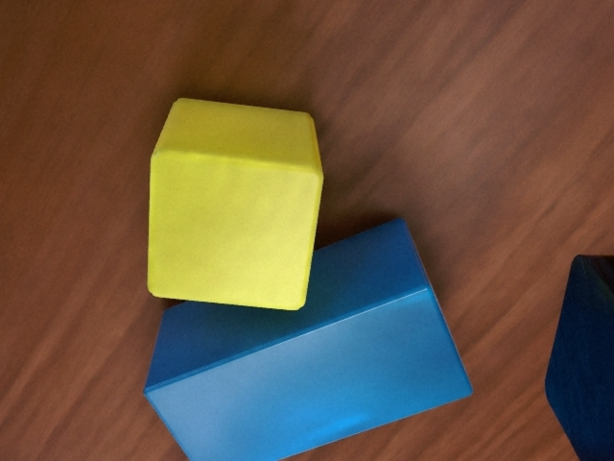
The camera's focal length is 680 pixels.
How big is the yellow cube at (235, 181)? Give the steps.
True size ≈ 3.9 cm
Endpoints: (223, 303), (243, 104)
Size in the image = √((243 - 223)² + (303 - 104)²) = 200 px
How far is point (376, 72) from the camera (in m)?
0.135
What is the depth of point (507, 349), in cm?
16.6
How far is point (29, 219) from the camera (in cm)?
14.9
